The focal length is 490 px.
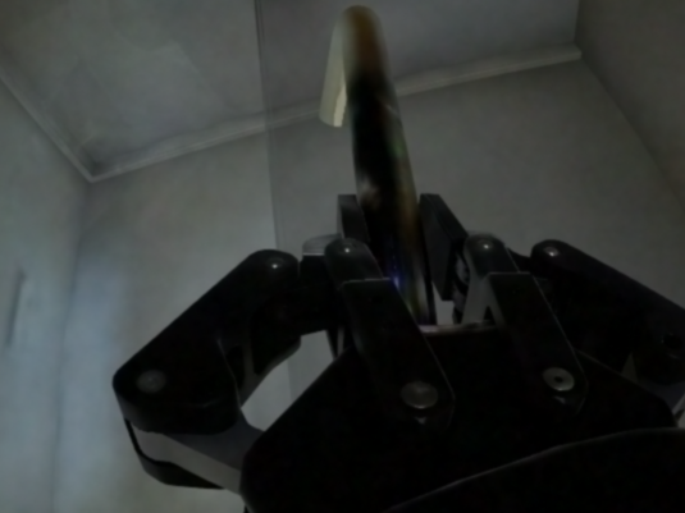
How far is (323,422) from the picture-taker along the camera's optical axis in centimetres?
7.8

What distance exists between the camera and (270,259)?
4.76 inches

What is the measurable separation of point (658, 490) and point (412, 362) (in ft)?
0.163

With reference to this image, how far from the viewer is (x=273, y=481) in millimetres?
67

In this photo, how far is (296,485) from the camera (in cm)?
6.7

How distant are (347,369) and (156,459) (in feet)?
0.136

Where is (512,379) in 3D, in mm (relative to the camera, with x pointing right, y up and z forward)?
(32, -23, 87)

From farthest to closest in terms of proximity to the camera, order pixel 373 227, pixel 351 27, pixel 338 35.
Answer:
pixel 338 35 → pixel 351 27 → pixel 373 227

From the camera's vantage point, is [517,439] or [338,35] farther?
[338,35]

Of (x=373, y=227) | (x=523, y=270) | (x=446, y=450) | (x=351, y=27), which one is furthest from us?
(x=351, y=27)

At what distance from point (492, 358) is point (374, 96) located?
0.120 m

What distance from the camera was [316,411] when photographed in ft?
0.263

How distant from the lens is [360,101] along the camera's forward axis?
0.591ft

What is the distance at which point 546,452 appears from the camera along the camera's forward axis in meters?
0.044

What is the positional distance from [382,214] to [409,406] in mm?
90

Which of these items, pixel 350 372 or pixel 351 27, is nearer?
pixel 350 372

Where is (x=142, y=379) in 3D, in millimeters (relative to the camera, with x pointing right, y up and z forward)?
(-36, -23, 81)

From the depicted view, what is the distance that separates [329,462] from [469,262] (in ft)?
0.234

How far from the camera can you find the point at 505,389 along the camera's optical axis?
84 millimetres

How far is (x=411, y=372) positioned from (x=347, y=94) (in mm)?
140

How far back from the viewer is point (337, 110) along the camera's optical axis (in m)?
0.264

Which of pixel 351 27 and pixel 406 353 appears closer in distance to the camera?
pixel 406 353

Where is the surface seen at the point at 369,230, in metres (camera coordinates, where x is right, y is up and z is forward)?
(0.009, 0.008, 0.156)
